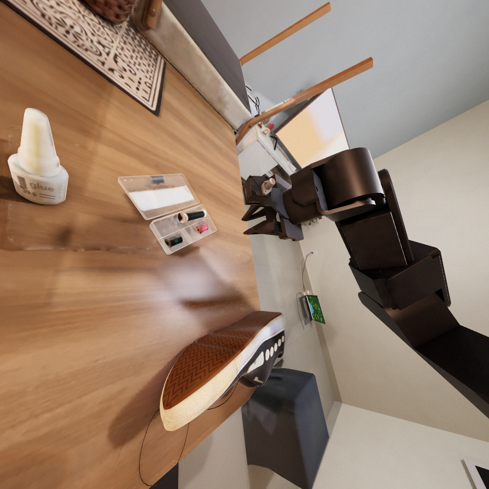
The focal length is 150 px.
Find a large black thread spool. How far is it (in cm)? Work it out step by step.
Location: (199, 213)
Endpoints: (178, 218), (206, 211)
Size in pixels = √((206 - 178)² + (218 - 211)²) = 29 px
Real size ≈ 6.4 cm
Distance from the camera = focal length · real size / size in pixels = 150 · 6.4 / 29 = 33.1 cm
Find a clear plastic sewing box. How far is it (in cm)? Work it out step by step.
Location: (168, 196)
Endpoints: (153, 174), (166, 214)
Size in pixels = √((166 - 153)² + (214 - 174)²) = 42 px
Real size ≈ 7.8 cm
Distance from the camera = focal length · real size / size in pixels = 150 · 7.8 / 42 = 27.9 cm
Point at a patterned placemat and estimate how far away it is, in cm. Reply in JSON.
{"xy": [106, 41], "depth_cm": 31.4}
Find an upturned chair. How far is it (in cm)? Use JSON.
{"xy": [178, 43], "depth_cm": 42.4}
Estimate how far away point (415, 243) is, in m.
0.264
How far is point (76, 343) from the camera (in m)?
0.167
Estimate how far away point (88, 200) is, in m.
0.213
